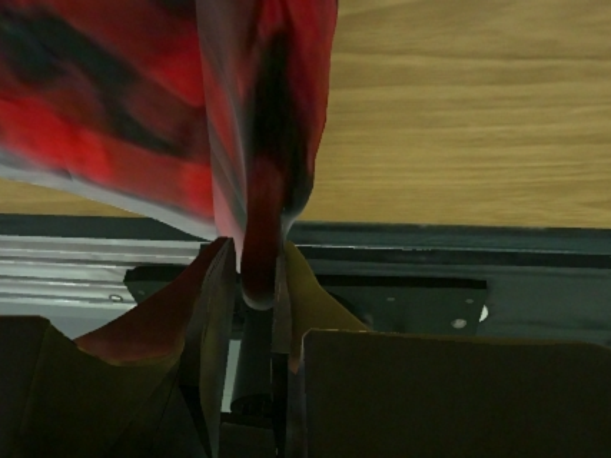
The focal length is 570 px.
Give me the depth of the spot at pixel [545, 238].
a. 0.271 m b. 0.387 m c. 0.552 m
a.
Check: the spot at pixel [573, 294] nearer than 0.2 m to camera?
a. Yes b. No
b.
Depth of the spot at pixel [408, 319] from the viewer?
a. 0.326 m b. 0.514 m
a.
